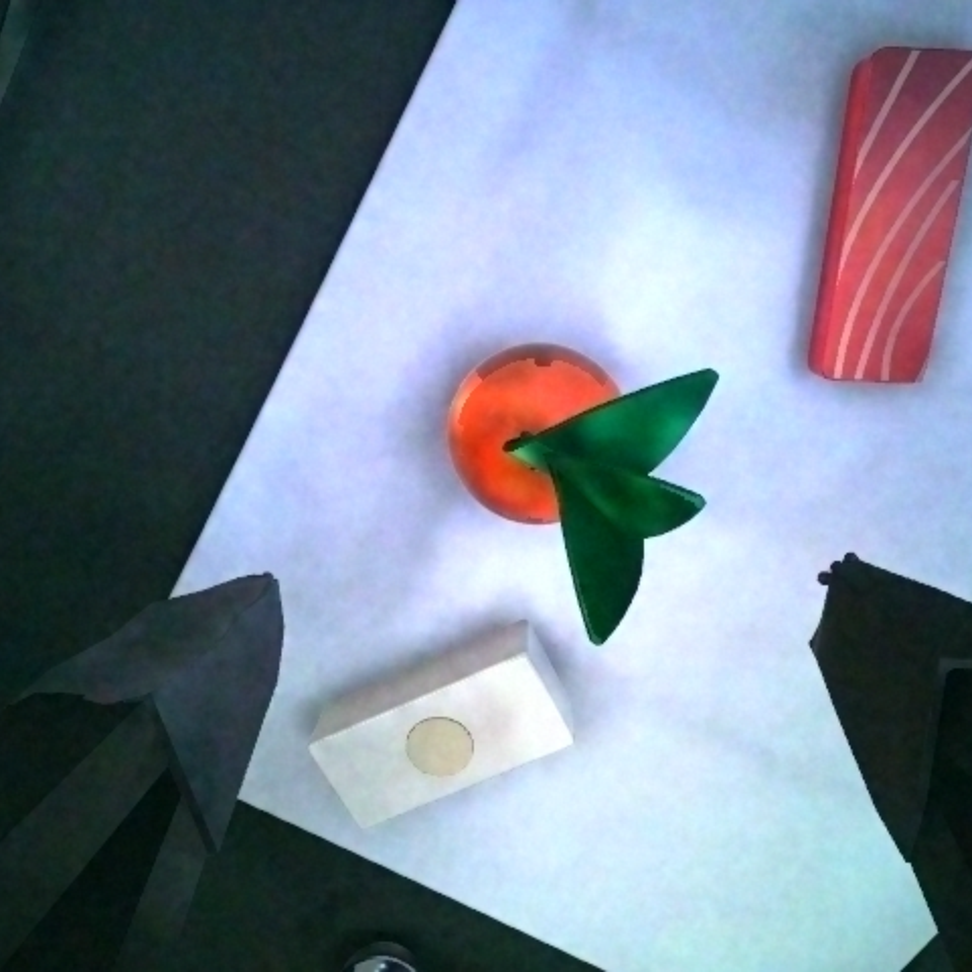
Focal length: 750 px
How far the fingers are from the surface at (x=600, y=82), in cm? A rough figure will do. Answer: Approximately 14 cm.
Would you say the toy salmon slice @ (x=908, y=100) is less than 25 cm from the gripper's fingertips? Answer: Yep.
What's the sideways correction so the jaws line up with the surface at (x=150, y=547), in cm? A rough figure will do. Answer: Left 11 cm.
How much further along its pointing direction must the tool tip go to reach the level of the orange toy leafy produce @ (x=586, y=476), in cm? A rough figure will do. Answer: Approximately 4 cm.
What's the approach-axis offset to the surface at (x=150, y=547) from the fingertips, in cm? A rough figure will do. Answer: Approximately 10 cm.
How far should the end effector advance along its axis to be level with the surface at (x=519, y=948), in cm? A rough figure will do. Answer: Approximately 5 cm.
